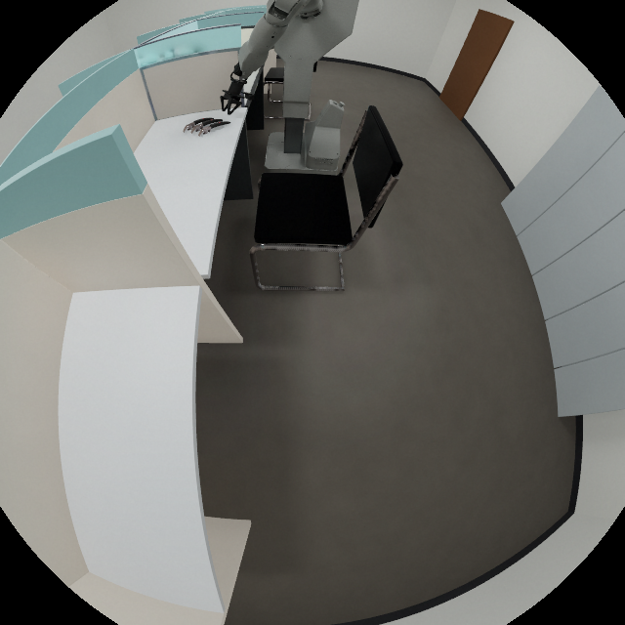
1. Depth reading at the chair at (312,221)?
approximately 41 inches
2. For this image, determine the depth of pixel (307,240).
approximately 40 inches
3. Give me the range from the camera to pixel (303,30).
approximately 27 inches
4. Work out how far pixel (327,213) is from the camera's viewpoint.
approximately 42 inches
5. Roughly how far is pixel (327,213) from the chair at (312,221) in the actual scene?
approximately 3 inches
6. Compute the depth of pixel (336,203) in camera coordinates.
approximately 43 inches
7. Need depth of pixel (286,228) from the camera.
approximately 40 inches
8. From where this photo was taken, how far away is pixel (236,157)?
approximately 51 inches
